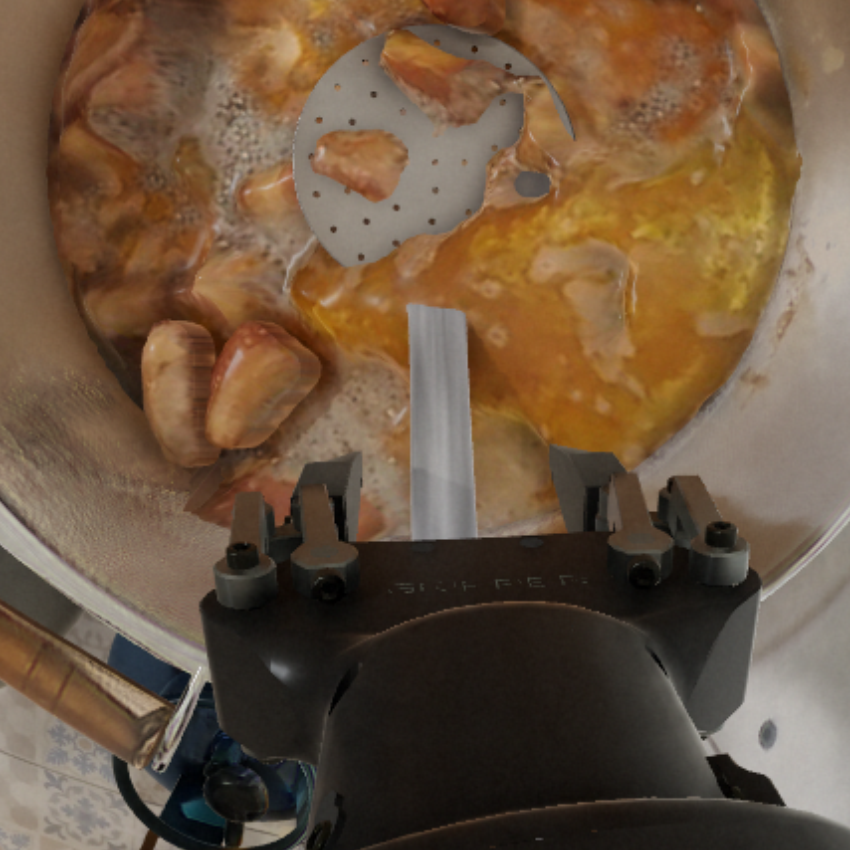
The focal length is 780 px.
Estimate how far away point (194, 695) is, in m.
0.215
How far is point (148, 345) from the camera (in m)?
0.286
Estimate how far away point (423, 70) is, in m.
0.288
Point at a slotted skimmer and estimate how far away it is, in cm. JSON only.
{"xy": [355, 84], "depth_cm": 29.7}
